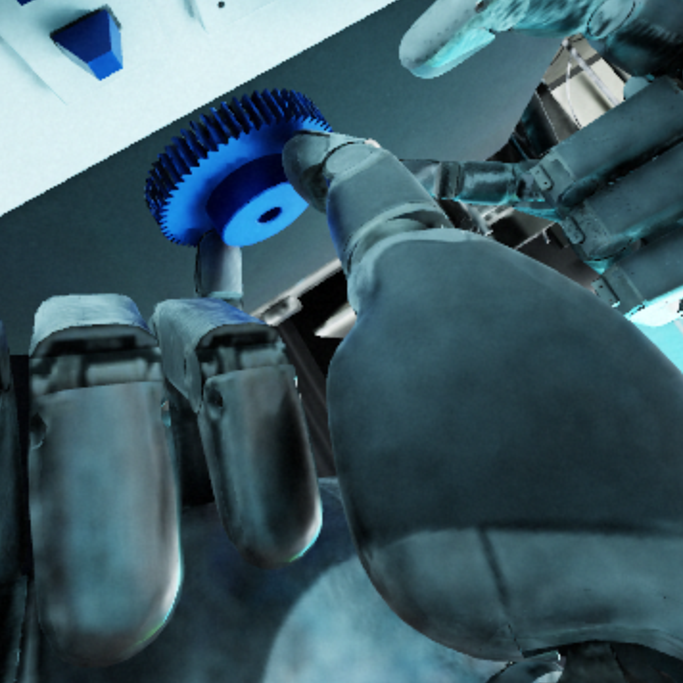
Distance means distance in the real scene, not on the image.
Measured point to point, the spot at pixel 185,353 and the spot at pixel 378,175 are 5.2cm apart.
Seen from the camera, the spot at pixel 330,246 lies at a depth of 63.6cm.
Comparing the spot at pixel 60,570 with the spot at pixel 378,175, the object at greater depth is the spot at pixel 378,175.
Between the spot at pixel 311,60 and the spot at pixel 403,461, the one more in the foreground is the spot at pixel 403,461.
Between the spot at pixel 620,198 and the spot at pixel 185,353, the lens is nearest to the spot at pixel 185,353.
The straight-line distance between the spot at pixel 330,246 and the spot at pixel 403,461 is 61.0cm.
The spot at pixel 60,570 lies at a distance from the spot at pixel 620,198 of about 16.3cm.
